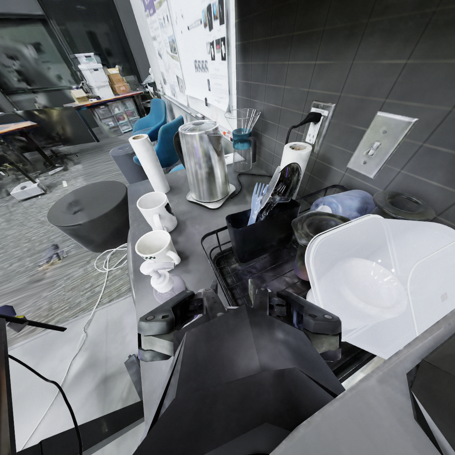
Which way is the black dish rack at [215, 267] from the fingertips, left or right, and how far?
3.3 centimetres to the left
Which way is the blue plastic fork from the fingertips, left or right, and how far?
5.8 centimetres to the right
Which way is the surface at [170, 270] from the fingertips, left or right, and how far?
16.4 centimetres to the left
Which way is the white mug at [158, 241] from the fingertips, left or right, and how far?
19.9 centimetres to the left
Which way is the black spoon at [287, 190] from the fingertips, left or right, and how far?
11.2 centimetres to the right
Which way is the silver electric kettle at [205, 170] from the fingertips, left or right, and how far?
7.7 centimetres to the left
